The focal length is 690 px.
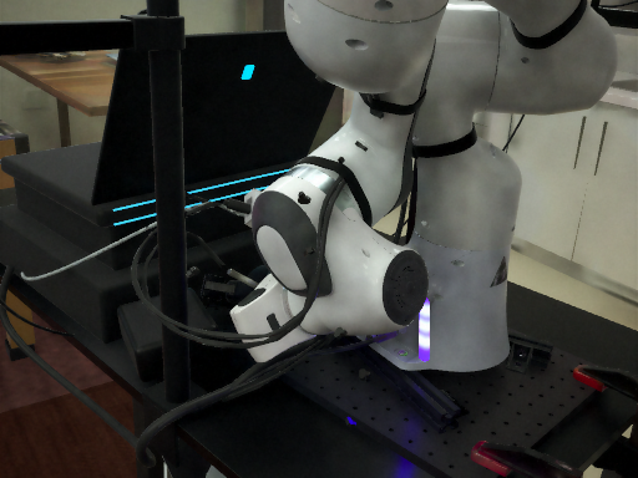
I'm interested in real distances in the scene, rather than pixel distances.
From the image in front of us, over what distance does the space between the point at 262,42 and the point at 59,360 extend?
1.754 m

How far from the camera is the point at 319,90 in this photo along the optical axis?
3.290ft

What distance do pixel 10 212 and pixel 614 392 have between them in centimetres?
89.5

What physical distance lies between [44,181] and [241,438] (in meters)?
0.468

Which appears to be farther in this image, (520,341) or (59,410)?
(59,410)

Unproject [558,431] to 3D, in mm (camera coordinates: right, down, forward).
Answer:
(262, 210, 756)

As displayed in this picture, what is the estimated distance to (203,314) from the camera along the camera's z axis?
0.839 m

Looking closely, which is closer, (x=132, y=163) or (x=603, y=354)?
(x=132, y=163)

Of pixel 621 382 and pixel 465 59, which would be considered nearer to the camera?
pixel 465 59

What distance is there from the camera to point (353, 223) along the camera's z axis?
2.043 feet

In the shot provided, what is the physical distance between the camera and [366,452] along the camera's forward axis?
0.710 m

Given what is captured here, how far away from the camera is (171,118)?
0.636 metres

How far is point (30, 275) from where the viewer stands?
99.9 cm

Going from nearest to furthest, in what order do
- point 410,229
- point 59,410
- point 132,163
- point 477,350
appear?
point 477,350
point 132,163
point 410,229
point 59,410

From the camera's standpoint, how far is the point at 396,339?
0.811 meters

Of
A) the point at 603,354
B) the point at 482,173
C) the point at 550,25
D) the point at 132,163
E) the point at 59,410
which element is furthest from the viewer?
the point at 59,410

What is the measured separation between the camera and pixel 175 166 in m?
0.654

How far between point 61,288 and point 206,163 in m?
0.256

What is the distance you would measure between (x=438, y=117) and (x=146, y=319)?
419mm

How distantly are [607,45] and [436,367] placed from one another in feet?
1.235

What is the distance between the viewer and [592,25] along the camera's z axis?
2.119ft

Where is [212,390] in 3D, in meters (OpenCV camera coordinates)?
(-0.123, 0.175, 0.799)

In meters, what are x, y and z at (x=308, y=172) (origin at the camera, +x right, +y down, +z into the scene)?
(-0.010, -0.061, 0.638)
